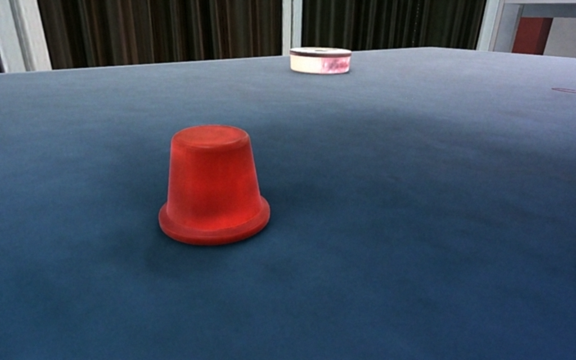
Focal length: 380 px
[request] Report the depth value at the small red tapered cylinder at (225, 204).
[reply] 4.0in
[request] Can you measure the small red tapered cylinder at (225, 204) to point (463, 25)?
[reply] 47.2in
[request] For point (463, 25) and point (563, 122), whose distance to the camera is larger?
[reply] point (463, 25)
